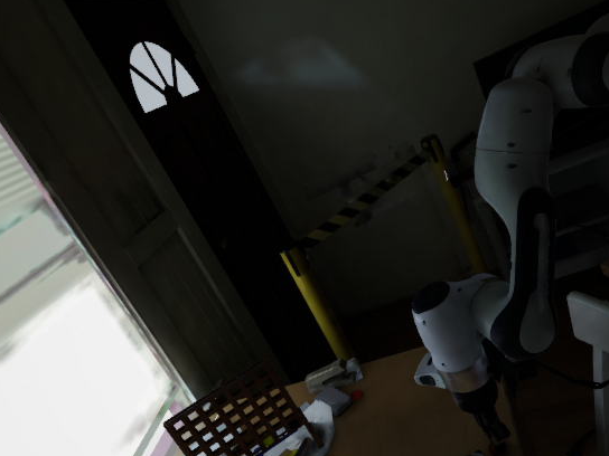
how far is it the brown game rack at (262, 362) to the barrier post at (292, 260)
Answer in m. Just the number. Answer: 0.53
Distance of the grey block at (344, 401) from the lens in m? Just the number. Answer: 1.24
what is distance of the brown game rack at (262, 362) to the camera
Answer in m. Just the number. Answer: 1.13
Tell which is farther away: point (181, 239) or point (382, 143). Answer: point (382, 143)
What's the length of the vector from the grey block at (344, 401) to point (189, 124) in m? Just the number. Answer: 1.52
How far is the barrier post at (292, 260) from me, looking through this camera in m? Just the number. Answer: 1.62
